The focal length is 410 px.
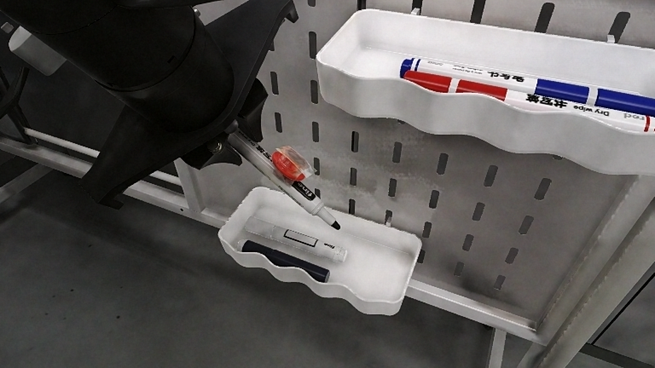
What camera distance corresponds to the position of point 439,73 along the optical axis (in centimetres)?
25.3

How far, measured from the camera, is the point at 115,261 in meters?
0.965

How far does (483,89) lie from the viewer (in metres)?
0.234

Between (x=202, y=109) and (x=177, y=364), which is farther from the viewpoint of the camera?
(x=177, y=364)

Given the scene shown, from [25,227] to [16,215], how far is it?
0.191 ft

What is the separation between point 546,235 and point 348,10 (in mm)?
249

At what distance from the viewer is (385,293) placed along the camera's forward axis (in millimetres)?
399

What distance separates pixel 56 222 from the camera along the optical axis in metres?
1.056

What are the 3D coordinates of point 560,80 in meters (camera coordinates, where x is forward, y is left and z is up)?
(0.266, -0.151, 0.067)

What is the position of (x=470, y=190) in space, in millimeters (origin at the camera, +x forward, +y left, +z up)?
(356, -124, -6)

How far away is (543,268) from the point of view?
377 millimetres

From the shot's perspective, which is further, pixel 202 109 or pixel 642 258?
pixel 642 258

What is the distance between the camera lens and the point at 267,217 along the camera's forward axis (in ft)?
1.548

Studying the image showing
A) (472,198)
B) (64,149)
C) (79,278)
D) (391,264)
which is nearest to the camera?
(472,198)

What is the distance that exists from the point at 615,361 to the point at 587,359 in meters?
0.047

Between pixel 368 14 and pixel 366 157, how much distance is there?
13.1cm

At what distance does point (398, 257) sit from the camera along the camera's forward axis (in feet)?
1.405
